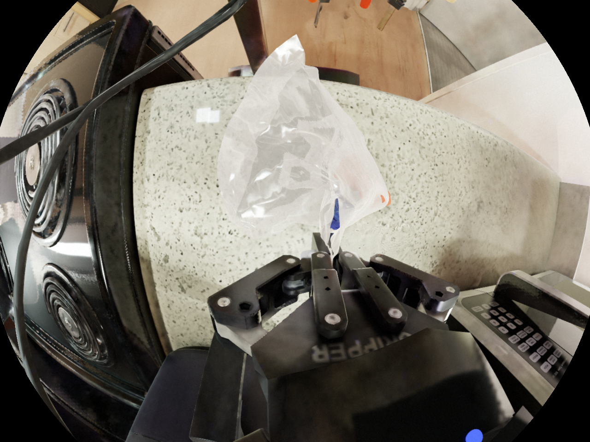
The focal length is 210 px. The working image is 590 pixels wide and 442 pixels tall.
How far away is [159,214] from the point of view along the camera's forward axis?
20.2 centimetres

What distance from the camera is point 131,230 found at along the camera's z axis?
0.655 ft

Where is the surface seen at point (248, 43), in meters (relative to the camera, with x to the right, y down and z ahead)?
(-0.167, -0.635, 0.561)

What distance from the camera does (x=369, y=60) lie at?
0.929m

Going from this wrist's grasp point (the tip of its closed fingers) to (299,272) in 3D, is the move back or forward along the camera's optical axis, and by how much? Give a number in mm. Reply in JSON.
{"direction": "back", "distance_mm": 55}

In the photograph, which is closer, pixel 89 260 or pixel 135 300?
pixel 89 260

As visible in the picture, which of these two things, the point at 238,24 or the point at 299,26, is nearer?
the point at 238,24

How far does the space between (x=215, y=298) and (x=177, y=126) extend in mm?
188

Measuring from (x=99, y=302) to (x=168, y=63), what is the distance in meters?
0.337

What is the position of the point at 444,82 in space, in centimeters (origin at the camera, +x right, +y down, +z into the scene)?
(98.8, -91.8, 95.1)

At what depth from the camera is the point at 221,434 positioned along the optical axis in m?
0.084

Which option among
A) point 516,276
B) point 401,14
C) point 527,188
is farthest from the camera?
point 401,14

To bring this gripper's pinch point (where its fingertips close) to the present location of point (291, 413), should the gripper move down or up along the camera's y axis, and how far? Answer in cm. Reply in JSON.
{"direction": "down", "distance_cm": 2.2}

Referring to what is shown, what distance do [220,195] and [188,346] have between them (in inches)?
8.57

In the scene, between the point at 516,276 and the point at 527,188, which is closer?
the point at 516,276

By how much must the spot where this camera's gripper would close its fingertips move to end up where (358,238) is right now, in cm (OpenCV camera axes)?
(4.5, -0.1, 4.4)

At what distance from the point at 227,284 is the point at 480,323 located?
0.271 meters

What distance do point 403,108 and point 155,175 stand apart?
0.917 feet

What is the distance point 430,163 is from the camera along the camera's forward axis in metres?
0.204

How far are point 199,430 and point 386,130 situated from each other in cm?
30.8

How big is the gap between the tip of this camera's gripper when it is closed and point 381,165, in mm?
105

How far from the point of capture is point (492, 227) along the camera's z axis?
0.226 meters

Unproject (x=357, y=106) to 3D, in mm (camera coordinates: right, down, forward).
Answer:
(64, -117, 189)

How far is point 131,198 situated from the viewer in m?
0.197

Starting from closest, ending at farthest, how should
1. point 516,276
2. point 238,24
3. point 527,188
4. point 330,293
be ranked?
1. point 330,293
2. point 516,276
3. point 527,188
4. point 238,24

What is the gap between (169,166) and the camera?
19.2 cm

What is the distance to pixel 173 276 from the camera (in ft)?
0.709
